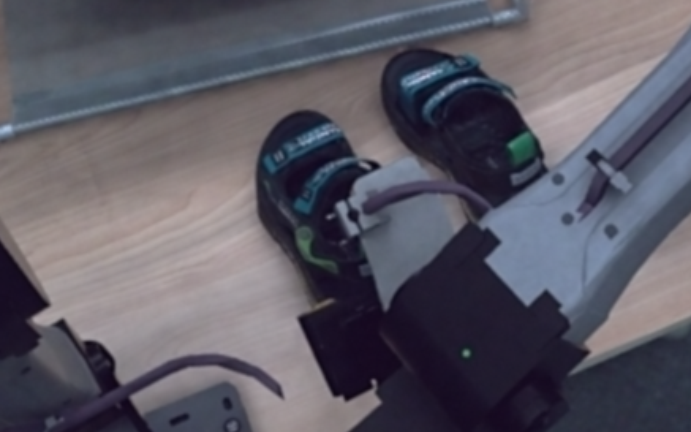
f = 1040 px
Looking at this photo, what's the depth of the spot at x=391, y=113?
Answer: 32.9 inches.
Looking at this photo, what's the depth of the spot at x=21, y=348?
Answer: 16.4 inches.
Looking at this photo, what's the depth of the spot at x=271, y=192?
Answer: 31.1 inches.
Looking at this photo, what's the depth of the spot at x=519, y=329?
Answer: 17.1 inches.
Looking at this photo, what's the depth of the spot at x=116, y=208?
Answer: 33.0 inches.
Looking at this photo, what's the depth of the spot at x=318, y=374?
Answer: 29.7 inches.
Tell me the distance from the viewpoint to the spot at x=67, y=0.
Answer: 37.4 inches.
